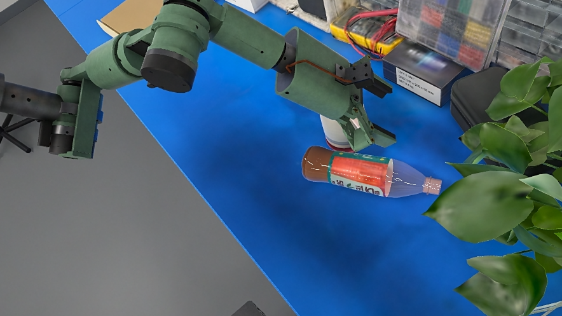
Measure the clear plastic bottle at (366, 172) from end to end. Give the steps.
Real size: about 22.7 cm
Opposite edges: (302, 160), (440, 187)
Size in the image = sqrt((440 - 302)^2 + (187 - 160)^2) = 141 px
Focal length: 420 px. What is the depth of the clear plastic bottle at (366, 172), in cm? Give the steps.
Distance = focal length * real size / size in the image = 420 * 22.7 / 141 = 67.6 cm
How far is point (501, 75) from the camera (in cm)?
70.5
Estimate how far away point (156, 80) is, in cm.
45.6
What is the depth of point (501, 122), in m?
0.656
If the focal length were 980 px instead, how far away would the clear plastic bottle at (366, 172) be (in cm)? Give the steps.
Distance = focal length * real size / size in the image = 980 * 22.7 / 141 = 157.8 cm
